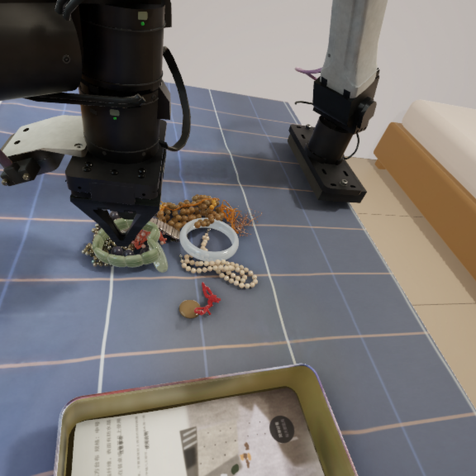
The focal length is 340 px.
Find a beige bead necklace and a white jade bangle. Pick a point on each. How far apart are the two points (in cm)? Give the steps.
Beige bead necklace: at (231, 265), depth ≈ 41.9 cm
White jade bangle: at (223, 255), depth ≈ 41.3 cm
Offset in the image plane ≈ 1.6 cm
Depth offset = 41.9 − 41.3 = 0.6 cm
Distance = √(offset in the image plane² + depth offset²) = √(1.6² + 0.6²) = 1.7 cm
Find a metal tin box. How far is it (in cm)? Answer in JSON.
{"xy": [328, 428], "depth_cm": 28.4}
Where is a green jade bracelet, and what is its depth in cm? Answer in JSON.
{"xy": [153, 240], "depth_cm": 38.8}
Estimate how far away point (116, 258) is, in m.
0.37
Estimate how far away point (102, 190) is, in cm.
25.0
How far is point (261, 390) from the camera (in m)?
0.33
